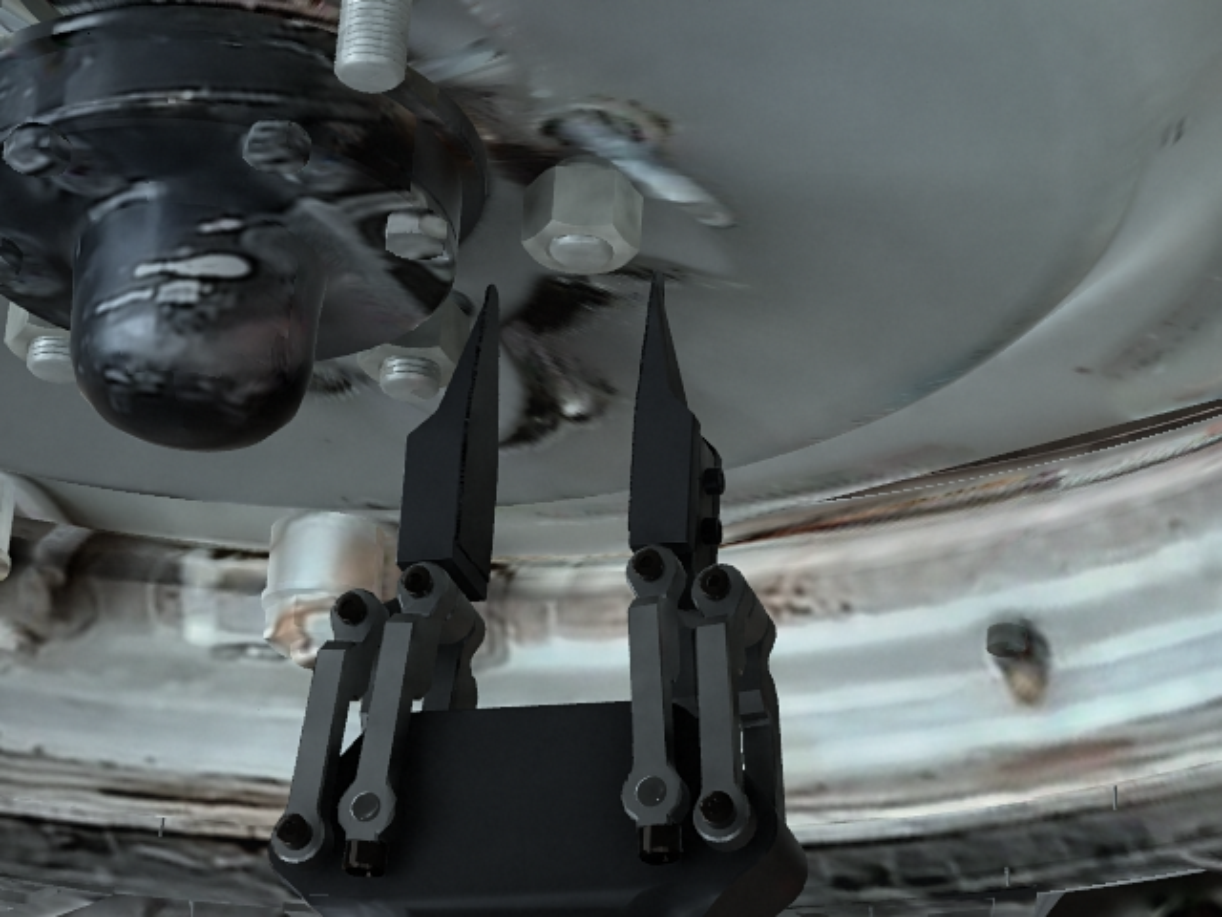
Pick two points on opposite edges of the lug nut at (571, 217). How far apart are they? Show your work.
True size: about 2.2 cm
Edges: (523, 215), (641, 222)
Size in pixels = sqrt((641 - 523)^2 + (222 - 215)^2) = 118 px
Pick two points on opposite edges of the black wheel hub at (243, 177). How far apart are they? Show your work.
True size: about 8.3 cm
Edges: (243, 11), (243, 448)
Size in pixels = 448 - 11 = 437 px
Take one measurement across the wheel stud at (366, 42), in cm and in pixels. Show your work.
True size: about 1.2 cm
Edges: (338, 39), (406, 48)
Size in pixels = sqrt((406 - 338)^2 + (48 - 39)^2) = 69 px
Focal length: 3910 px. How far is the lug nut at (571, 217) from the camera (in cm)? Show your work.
Distance from the camera = focal length * true size / size in pixels = 3910 * 2.2 / 118 = 72.9 cm
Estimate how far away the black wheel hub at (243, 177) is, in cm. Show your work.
Distance from the camera = focal length * true size / size in pixels = 3910 * 8.3 / 437 = 74.3 cm
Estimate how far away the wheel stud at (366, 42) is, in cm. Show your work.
Distance from the camera = focal length * true size / size in pixels = 3910 * 1.2 / 69 = 68.0 cm
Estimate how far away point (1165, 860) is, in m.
0.99
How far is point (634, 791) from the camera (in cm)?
67.2
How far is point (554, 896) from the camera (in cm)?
67.5
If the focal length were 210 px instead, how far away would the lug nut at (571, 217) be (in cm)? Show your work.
Distance from the camera = focal length * true size / size in pixels = 210 * 2.2 / 118 = 3.9 cm
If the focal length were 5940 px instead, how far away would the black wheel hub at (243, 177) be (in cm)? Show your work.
Distance from the camera = focal length * true size / size in pixels = 5940 * 8.3 / 437 = 112.8 cm
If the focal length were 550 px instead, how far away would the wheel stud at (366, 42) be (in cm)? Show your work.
Distance from the camera = focal length * true size / size in pixels = 550 * 1.2 / 69 = 9.6 cm
